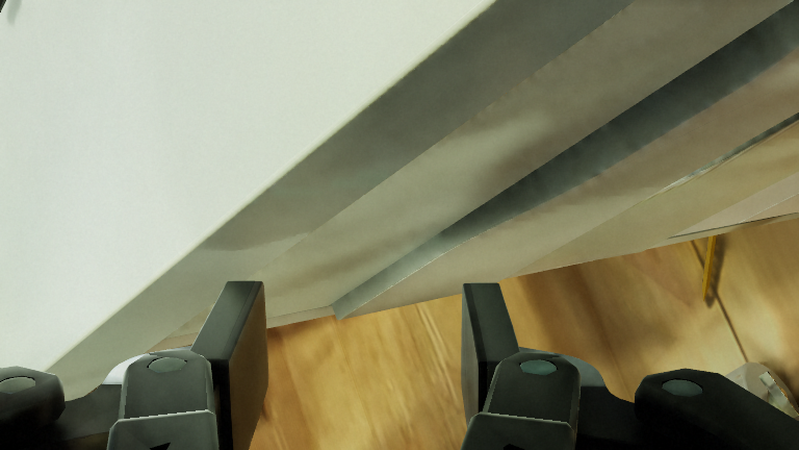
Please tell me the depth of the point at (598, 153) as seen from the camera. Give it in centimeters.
32.2 centimeters
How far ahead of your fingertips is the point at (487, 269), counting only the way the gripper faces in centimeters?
23.1 centimeters
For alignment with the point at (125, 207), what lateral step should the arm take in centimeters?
5.5 centimeters left
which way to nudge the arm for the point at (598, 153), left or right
right
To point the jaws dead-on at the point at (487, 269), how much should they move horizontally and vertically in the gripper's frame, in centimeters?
4.6 centimeters right and 6.7 centimeters down
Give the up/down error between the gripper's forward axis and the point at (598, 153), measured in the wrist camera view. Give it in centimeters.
0.2 centimeters up
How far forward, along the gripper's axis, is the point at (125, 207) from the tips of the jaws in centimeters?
3.8 centimeters
